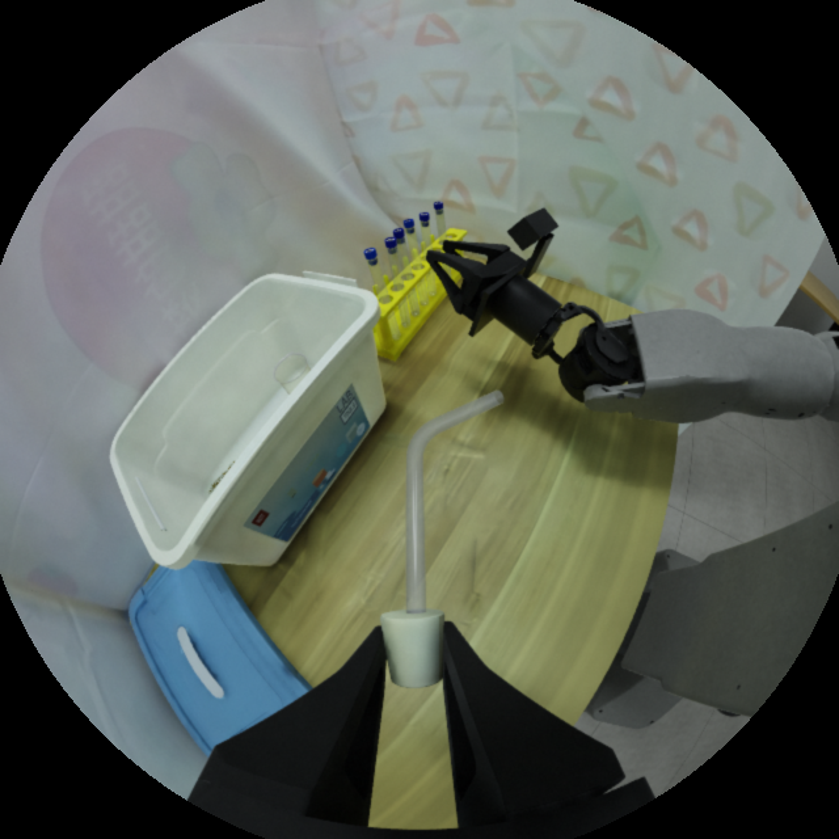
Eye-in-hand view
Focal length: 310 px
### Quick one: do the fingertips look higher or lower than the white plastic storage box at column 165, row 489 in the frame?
Lower

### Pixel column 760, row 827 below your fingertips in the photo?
Yes

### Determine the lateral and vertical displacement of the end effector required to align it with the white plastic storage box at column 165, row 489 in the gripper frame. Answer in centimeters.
32.1 cm to the left, 3.7 cm down

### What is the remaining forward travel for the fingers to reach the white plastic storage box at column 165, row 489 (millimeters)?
Roughly 198 mm

